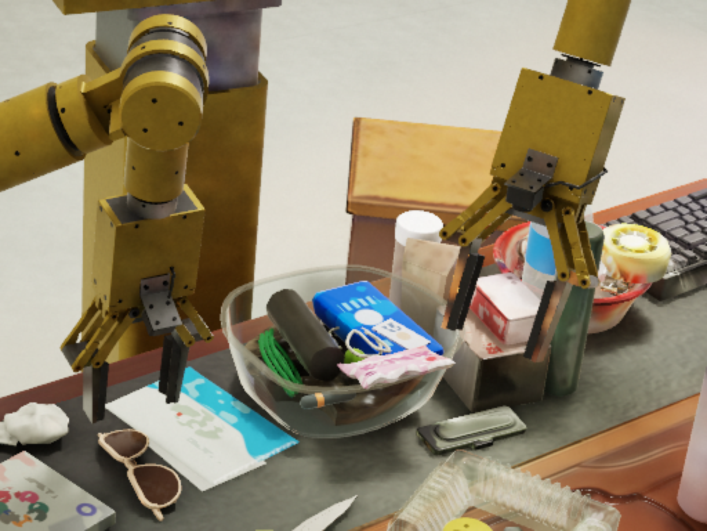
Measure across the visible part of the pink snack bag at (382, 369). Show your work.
Real size ~ 8.9 cm
Edges: (350, 377), (441, 355)
Apparent size = sqrt((441 - 350)**2 + (377 - 355)**2) = 94 px
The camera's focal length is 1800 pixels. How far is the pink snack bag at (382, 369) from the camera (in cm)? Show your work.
Distance from the camera = focal length * real size / apparent size = 1800 * 8.9 / 94 = 170.4 cm
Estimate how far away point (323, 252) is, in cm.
312.2
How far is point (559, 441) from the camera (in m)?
1.772
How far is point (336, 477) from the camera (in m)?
1.692
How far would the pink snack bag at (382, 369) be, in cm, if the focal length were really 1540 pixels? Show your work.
Distance from the camera = focal length * real size / apparent size = 1540 * 8.9 / 94 = 145.8 cm
